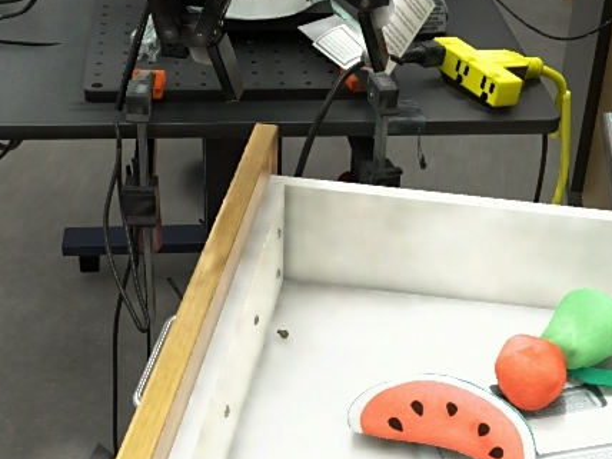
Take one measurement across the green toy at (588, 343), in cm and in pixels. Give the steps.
Actual size ≈ 7.1 cm
Endpoints: (584, 381), (594, 288)
Size in the image = √((594 - 584)² + (381 - 288)²) = 94 px
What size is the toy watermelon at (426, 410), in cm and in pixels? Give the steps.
Actual size ≈ 12.1 cm
Endpoints: (363, 392), (534, 441)
Size in the image = √((534 - 363)² + (441 - 392)²) = 178 px
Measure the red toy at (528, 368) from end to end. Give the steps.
Actual size ≈ 5.1 cm
Endpoints: (504, 344), (556, 395)
Size in the image = √((556 - 504)² + (395 - 344)²) = 73 px
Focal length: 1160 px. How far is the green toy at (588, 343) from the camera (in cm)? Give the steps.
Depth = focal length · actual size / size in the image = 1160 · 7.1 / 94 = 87.6 cm
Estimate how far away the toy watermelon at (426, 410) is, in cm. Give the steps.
Depth = focal length · actual size / size in the image = 1160 · 12.1 / 178 = 78.9 cm
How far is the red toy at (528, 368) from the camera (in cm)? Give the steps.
Depth = focal length · actual size / size in the image = 1160 · 5.1 / 73 = 81.0 cm
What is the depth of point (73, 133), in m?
1.069
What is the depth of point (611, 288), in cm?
94.6
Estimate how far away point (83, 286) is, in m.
2.195
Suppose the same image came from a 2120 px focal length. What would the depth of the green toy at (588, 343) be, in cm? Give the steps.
Depth = focal length · actual size / size in the image = 2120 · 7.1 / 94 = 160.1 cm
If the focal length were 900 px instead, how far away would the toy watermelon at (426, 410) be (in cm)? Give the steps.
Depth = focal length · actual size / size in the image = 900 · 12.1 / 178 = 61.2 cm
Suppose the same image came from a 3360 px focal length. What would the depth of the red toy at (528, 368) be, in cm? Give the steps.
Depth = focal length · actual size / size in the image = 3360 · 5.1 / 73 = 234.7 cm
